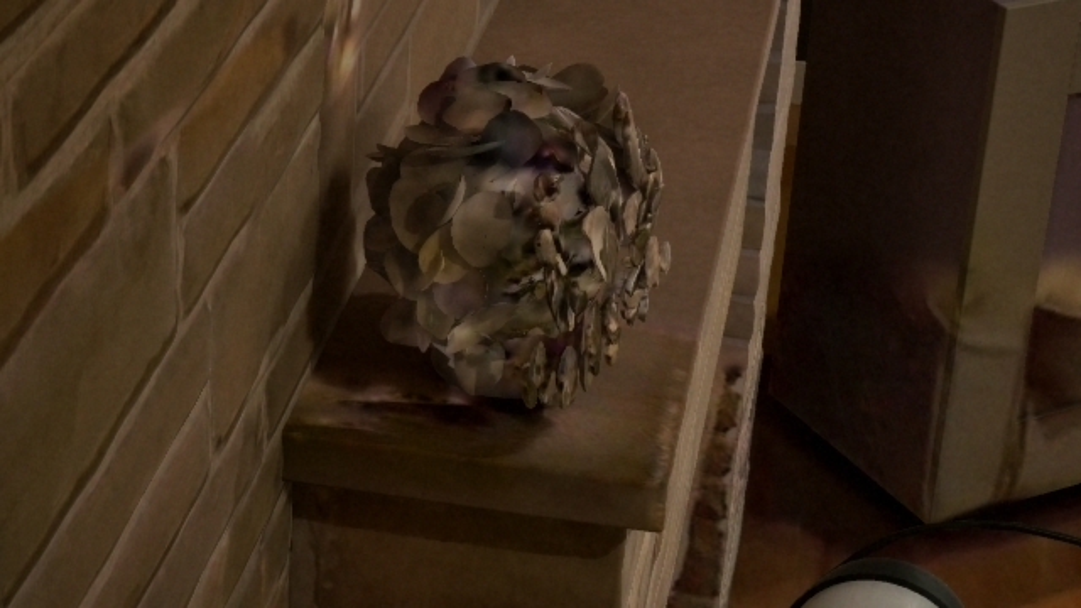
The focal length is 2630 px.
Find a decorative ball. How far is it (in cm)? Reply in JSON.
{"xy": [536, 218], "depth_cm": 168.7}
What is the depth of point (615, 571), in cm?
176.9
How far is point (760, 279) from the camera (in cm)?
328.5
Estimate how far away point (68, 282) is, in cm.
120.2
